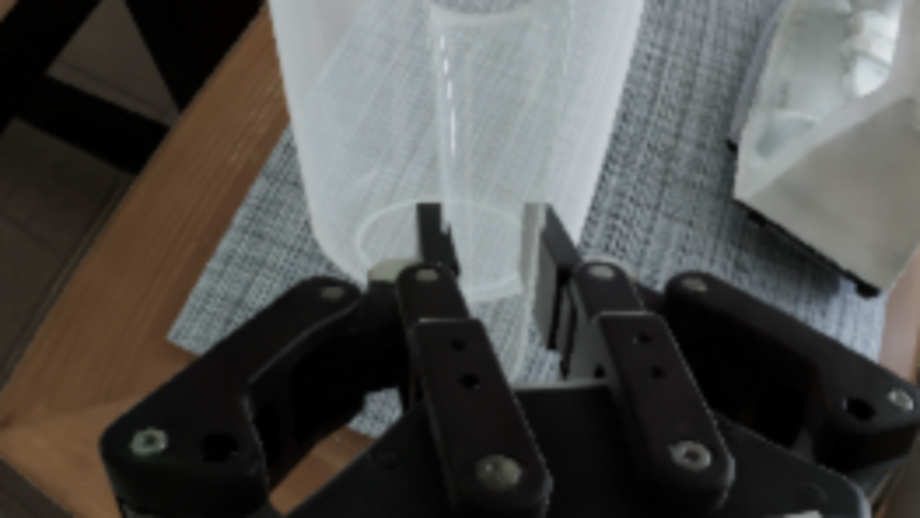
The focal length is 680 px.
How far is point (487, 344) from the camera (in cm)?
10.0
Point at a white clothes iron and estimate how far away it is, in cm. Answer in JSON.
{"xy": [848, 40], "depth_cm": 29.0}
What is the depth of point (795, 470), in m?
0.079
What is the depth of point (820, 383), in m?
0.093
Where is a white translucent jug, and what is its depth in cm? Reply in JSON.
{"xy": [421, 106], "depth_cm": 18.1}
